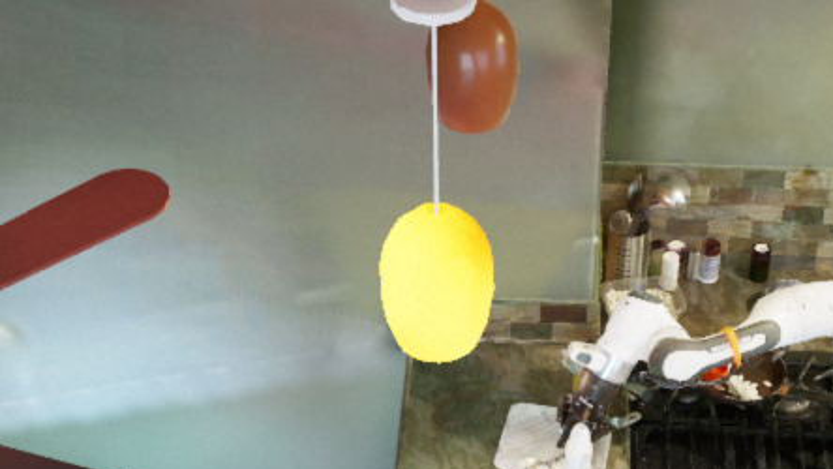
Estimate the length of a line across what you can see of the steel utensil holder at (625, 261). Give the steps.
Physical size ≈ 9.4 cm
Edges: (608, 246), (648, 249)
Size in the image = sqrt((648 - 608)^2 + (249 - 246)^2) = 40 px
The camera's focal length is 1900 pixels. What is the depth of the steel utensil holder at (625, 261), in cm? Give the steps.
Distance = focal length * physical size / size in the image = 1900 * 9.4 / 40 = 446.5 cm
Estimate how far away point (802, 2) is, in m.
4.093
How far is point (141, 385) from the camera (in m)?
4.210
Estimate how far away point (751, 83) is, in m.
4.231
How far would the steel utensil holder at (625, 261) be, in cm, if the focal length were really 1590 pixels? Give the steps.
Distance = focal length * physical size / size in the image = 1590 * 9.4 / 40 = 373.6 cm
